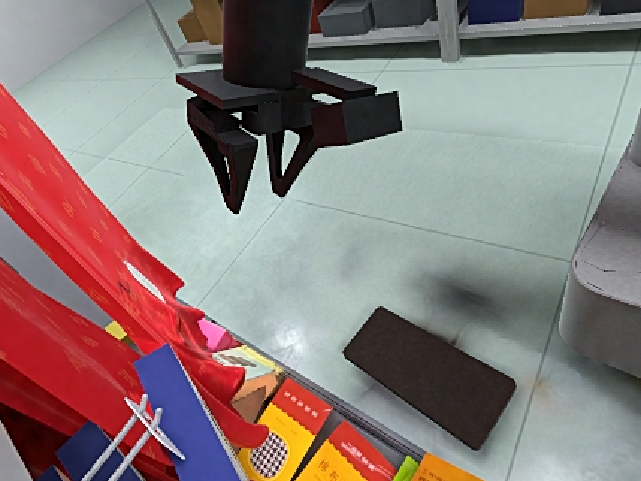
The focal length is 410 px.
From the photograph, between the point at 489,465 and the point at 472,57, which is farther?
the point at 472,57

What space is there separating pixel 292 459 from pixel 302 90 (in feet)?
2.060

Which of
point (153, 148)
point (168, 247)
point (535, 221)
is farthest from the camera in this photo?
point (153, 148)

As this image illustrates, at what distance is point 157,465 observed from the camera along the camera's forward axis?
0.503 meters

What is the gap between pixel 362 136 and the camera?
0.694ft

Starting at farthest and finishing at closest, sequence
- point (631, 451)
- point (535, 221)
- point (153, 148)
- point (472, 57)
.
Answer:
point (153, 148), point (472, 57), point (535, 221), point (631, 451)

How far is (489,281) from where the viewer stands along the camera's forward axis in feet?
3.341

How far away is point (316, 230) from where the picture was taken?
125.2 cm

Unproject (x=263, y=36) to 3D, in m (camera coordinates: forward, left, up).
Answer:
(0.230, 0.036, 0.123)

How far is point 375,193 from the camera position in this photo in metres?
1.293

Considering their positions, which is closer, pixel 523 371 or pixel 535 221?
pixel 523 371

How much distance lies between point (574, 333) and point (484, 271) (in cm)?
26.4

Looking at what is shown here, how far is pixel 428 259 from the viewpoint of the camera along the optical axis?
3.591 ft

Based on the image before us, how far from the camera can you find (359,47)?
6.541 ft

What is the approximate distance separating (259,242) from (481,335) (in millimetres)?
651

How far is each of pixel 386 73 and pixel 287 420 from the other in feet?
4.859

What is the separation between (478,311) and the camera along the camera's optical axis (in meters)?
0.978

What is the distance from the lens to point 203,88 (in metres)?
0.236

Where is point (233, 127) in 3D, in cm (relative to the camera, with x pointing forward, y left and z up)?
(25.9, 6.0, 7.7)

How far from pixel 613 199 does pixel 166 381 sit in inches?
30.86

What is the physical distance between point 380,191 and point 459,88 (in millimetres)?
566

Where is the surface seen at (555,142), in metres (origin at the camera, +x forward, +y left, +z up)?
(1.246, -0.623, 0.285)

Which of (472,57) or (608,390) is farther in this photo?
(472,57)
